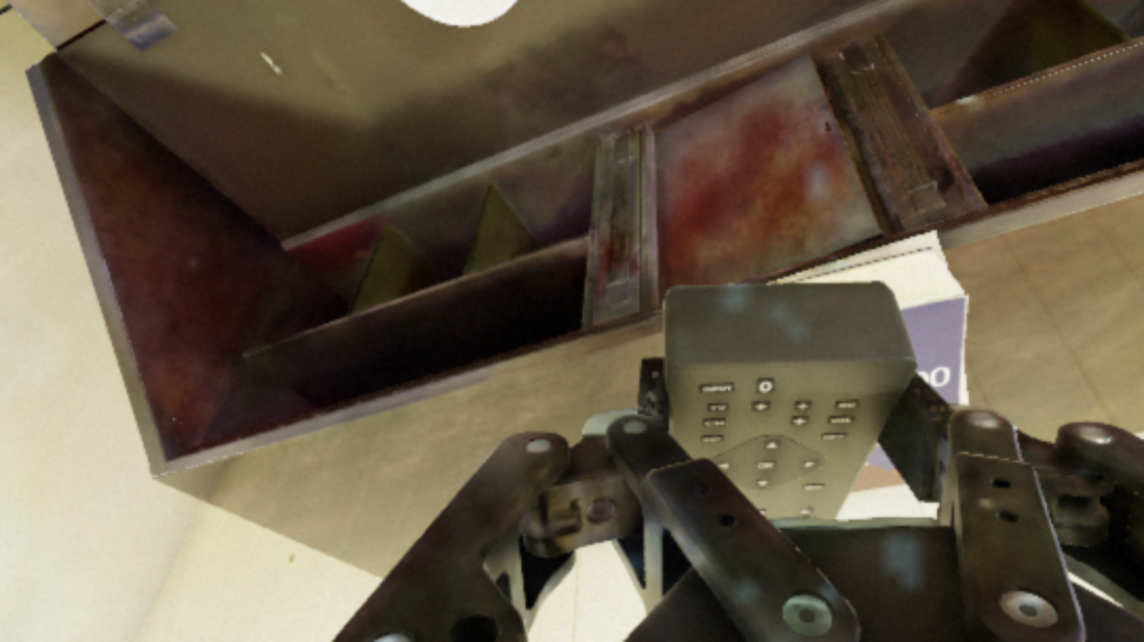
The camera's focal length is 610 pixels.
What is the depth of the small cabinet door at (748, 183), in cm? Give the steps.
True size ~ 14.7 cm
Endpoints: (656, 220), (848, 144)
Apparent size = sqrt((848 - 656)**2 + (220 - 144)**2) = 206 px
Depth = focal length * true size / apparent size = 610 * 14.7 / 206 = 43.5 cm
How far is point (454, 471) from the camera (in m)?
0.487
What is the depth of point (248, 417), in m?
0.549
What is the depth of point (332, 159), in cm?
56.4
